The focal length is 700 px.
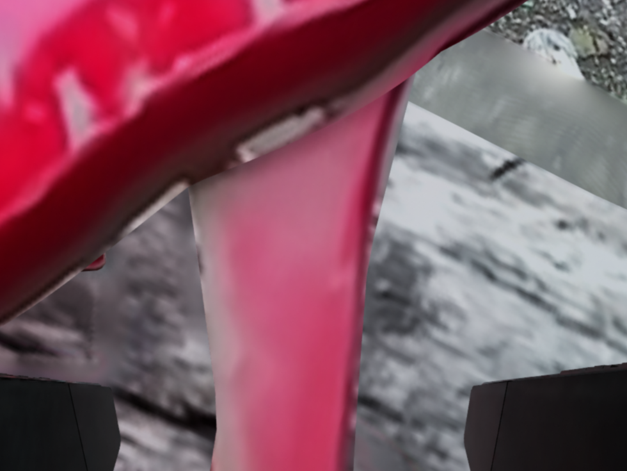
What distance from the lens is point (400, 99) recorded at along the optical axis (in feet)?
0.464

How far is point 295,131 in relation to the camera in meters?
0.134

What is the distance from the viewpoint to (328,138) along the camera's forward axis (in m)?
0.140

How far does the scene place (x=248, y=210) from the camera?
0.141 meters

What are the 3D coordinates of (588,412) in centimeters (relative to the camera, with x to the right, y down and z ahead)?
(2.6, 1.6, 6.5)

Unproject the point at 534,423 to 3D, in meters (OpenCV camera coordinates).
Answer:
(0.025, 0.021, 0.078)

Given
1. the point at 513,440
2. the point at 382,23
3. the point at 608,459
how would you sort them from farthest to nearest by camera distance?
the point at 382,23, the point at 513,440, the point at 608,459

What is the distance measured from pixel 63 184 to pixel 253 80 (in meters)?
0.041

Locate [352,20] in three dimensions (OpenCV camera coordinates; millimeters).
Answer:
(7, -37, 122)

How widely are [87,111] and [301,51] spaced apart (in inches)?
1.63

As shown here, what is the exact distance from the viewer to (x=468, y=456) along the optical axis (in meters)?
0.107

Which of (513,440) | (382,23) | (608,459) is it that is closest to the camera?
(608,459)

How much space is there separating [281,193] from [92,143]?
3.7 centimetres

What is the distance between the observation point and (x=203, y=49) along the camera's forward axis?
0.128 meters

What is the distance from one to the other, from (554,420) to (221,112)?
8.5cm

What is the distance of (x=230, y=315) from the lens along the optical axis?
0.142 metres

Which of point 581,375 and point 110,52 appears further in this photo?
point 110,52

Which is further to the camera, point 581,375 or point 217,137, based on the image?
point 217,137

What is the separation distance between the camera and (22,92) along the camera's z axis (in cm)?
12.7

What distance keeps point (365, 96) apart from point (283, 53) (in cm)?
1.8

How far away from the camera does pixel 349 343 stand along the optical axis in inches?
5.60

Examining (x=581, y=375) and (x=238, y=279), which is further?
(x=238, y=279)

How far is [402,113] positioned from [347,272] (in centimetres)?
3.4
